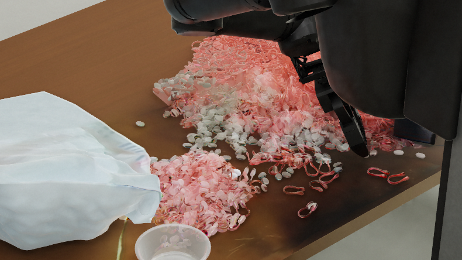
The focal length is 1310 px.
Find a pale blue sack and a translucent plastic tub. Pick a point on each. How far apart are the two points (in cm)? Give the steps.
Pale blue sack: pixel (19, 194), depth: about 197.3 cm
Translucent plastic tub: pixel (171, 237), depth: about 211.3 cm
Difference across the image: about 23.8 cm
Depth difference = 211.3 - 197.3 = 14.0 cm
Distance = sqrt(difference across the image^2 + depth difference^2) = sqrt(23.8^2 + 14.0^2) = 27.6 cm
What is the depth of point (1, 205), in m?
1.996
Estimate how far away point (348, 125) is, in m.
2.283
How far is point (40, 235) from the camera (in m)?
2.094
